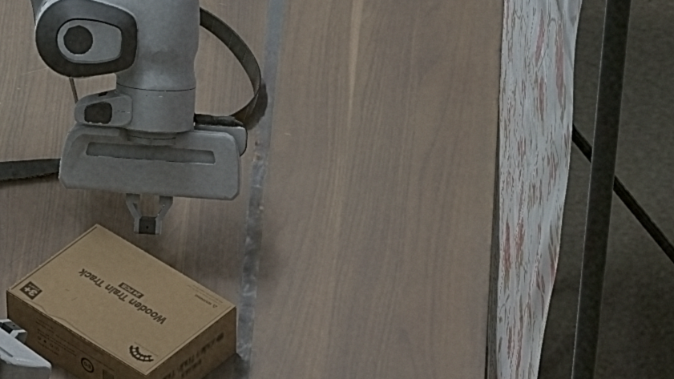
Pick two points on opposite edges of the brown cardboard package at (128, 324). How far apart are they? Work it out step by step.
Physical span ≈ 22.1 cm
Edges: (36, 267), (207, 373)
Span in pixels = √((207 − 36)² + (373 − 267)²) = 201 px
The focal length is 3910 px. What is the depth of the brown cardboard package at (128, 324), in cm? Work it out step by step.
Depth = focal length × physical span / span in pixels = 3910 × 22.1 / 201 = 429.9 cm
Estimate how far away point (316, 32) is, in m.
4.671
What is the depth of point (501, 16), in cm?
469.5
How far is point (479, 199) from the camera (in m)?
4.454
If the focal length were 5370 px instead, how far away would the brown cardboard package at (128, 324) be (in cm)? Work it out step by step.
Depth = focal length × physical span / span in pixels = 5370 × 22.1 / 201 = 590.4 cm
